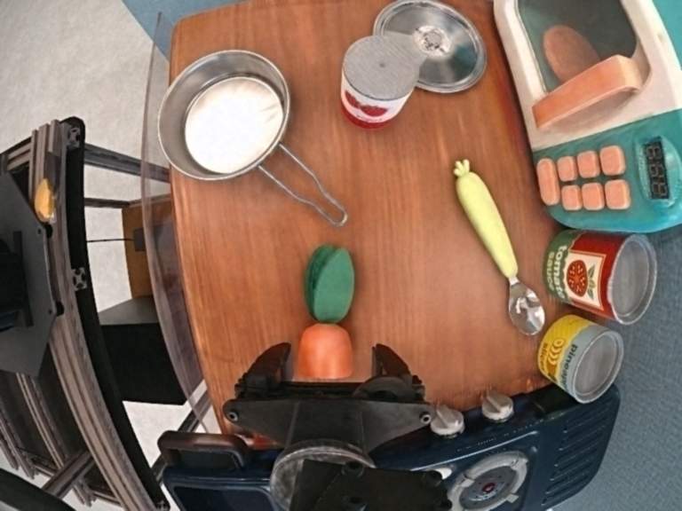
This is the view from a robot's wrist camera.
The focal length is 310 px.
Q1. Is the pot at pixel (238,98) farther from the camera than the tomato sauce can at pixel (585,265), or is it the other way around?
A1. the pot

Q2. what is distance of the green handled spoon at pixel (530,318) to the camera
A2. approximately 226 millimetres

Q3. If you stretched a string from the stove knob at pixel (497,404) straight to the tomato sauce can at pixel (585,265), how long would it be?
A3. approximately 132 millimetres

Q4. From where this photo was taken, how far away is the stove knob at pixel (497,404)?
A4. approximately 217 millimetres

